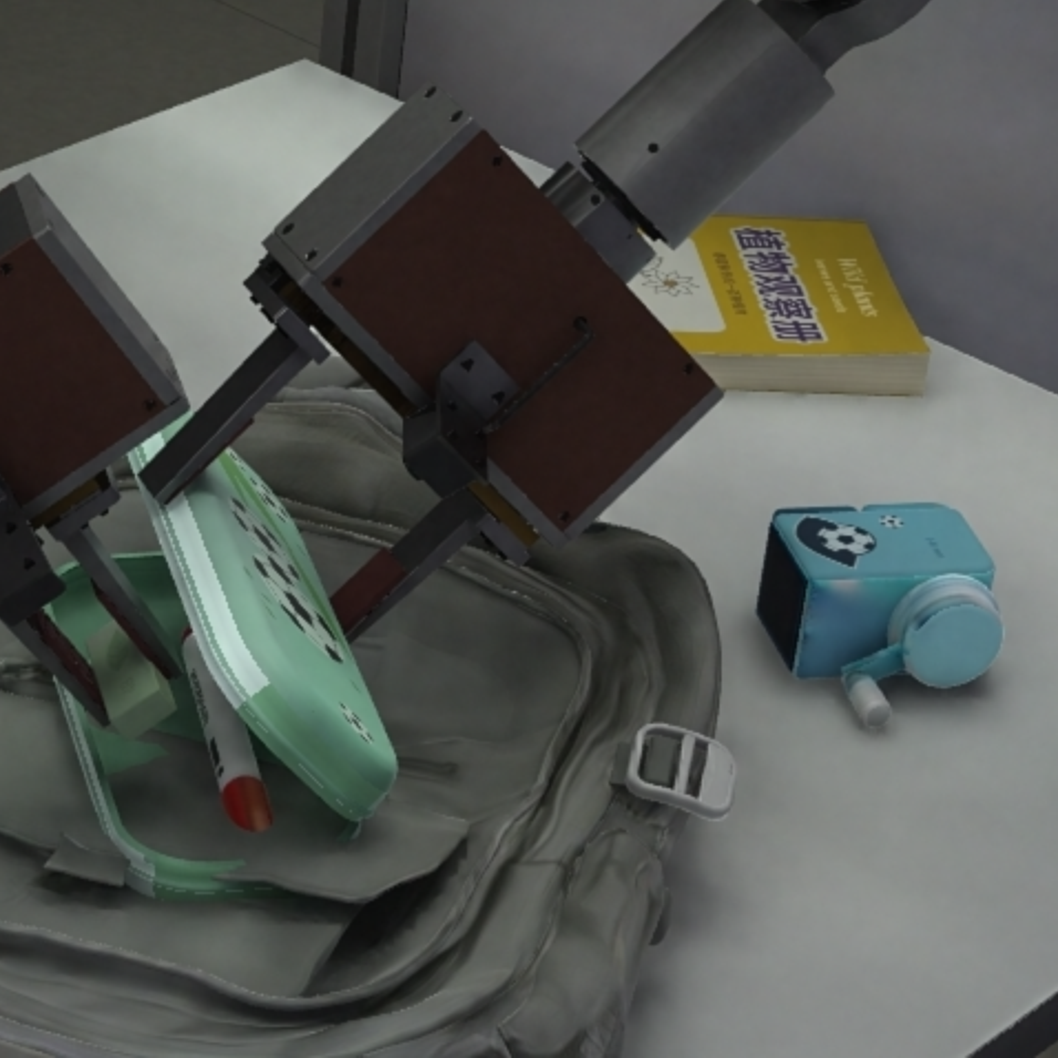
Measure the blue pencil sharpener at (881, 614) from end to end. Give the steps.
Real size: about 9.5 cm
Edge pixels: (761, 620), (1000, 610)
Size in pixels = sqrt((1000 - 761)^2 + (620 - 610)^2) = 239 px
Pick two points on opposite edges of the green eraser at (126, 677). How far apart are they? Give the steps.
Real size: about 2.0 cm
Edge pixels: (102, 695), (149, 661)
Size in pixels = sqrt((149 - 102)^2 + (695 - 661)^2) = 58 px
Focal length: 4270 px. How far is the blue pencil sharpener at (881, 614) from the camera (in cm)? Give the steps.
Depth = focal length * real size / size in pixels = 4270 * 9.5 / 239 = 169.7 cm
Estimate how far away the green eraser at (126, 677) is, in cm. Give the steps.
Depth = focal length * real size / size in pixels = 4270 * 2.0 / 58 = 147.2 cm
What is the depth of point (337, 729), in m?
1.400
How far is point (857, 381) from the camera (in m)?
1.863
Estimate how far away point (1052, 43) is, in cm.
190.0
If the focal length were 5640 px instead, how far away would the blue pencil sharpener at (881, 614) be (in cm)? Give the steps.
Depth = focal length * real size / size in pixels = 5640 * 9.5 / 239 = 224.2 cm
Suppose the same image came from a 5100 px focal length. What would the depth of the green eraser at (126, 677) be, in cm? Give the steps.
Depth = focal length * real size / size in pixels = 5100 * 2.0 / 58 = 175.9 cm
